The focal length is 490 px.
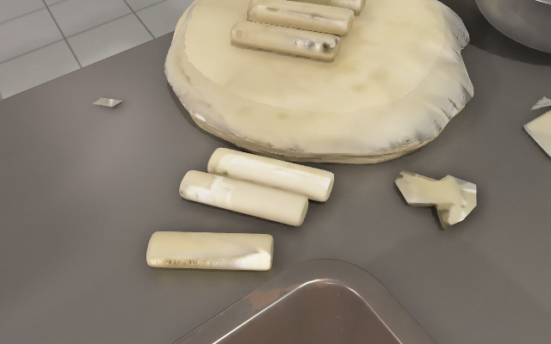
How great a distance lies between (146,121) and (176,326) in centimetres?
16.8

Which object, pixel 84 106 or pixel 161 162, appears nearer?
pixel 161 162

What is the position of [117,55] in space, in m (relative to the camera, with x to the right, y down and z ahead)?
(-0.139, -0.103, 0.427)

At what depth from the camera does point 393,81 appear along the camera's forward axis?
1.054 feet

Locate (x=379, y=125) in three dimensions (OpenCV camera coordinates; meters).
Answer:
(0.065, -0.030, 0.306)

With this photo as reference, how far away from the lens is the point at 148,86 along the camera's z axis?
1.299 ft

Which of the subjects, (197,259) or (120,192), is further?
(120,192)

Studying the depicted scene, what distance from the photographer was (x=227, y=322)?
0.21m

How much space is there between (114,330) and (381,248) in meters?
0.16

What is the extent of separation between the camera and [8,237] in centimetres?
31.1

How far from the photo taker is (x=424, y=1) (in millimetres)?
377

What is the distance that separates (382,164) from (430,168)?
0.099 feet

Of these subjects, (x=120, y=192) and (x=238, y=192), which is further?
(x=120, y=192)

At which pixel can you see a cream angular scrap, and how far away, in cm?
[459,202], 28.7 cm

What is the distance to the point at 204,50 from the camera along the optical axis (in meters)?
0.36

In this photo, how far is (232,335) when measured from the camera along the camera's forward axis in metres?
0.21

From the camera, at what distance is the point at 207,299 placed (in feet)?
0.89

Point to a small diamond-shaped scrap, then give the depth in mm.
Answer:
(112, 102), 382 mm

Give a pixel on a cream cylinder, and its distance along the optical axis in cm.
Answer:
(227, 254), 27.1 cm

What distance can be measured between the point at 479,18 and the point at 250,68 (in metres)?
0.21
